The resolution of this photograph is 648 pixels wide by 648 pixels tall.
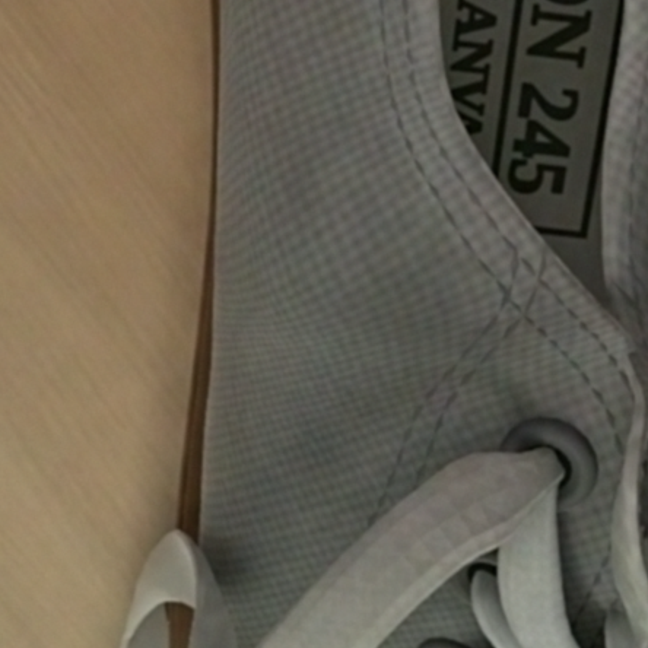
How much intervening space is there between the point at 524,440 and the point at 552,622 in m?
0.018

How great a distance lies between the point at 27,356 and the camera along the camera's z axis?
22.2cm

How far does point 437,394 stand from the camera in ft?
0.501

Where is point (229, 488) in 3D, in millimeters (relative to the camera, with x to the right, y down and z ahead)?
(-10, 17, 174)

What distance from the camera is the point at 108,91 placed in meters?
0.206

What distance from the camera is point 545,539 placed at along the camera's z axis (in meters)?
0.151

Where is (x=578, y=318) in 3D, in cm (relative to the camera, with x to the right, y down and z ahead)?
(2.3, 0.0, 14.7)

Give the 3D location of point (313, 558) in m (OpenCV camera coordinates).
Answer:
(-0.001, 0.024, 0.172)

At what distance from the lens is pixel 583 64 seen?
180 mm

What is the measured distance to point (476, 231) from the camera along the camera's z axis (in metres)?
0.147

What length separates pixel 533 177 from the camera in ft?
0.616

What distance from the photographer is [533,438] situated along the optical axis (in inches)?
5.91

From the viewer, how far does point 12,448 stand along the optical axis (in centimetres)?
22.7
